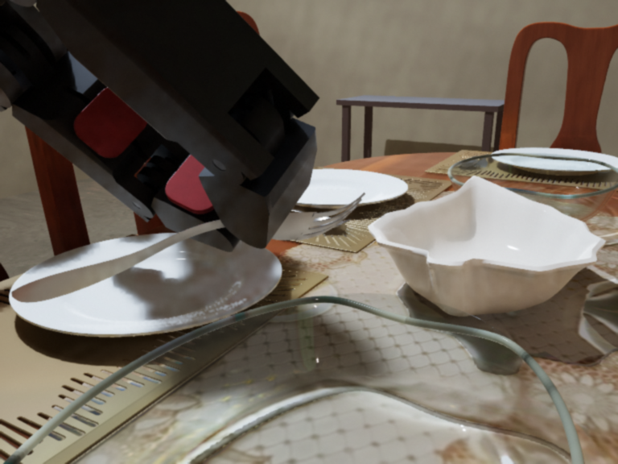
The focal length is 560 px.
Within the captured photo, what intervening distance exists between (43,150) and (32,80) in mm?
444

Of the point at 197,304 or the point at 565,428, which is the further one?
the point at 197,304

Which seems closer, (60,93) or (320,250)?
(60,93)

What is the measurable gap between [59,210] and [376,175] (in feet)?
1.79

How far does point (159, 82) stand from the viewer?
17.8 centimetres

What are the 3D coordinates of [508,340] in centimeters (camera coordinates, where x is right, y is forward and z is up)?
(12.7, 35.2, -6.9)

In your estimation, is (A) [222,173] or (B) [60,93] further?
(B) [60,93]

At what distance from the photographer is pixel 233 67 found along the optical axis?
19.0 cm

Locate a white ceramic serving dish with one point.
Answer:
[470,263]

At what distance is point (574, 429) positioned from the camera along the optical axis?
0.27 m

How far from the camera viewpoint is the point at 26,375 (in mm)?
424

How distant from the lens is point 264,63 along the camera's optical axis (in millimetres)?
196

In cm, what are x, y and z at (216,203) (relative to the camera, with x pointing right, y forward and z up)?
(-4.0, 23.9, 1.2)

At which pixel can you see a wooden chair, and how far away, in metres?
(593, 64), 1.328 metres

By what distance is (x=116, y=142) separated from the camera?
28.0 centimetres

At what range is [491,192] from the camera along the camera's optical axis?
686mm

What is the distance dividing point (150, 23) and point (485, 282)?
1.233ft

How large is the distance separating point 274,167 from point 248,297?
0.31 metres

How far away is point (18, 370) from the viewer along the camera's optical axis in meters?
0.43
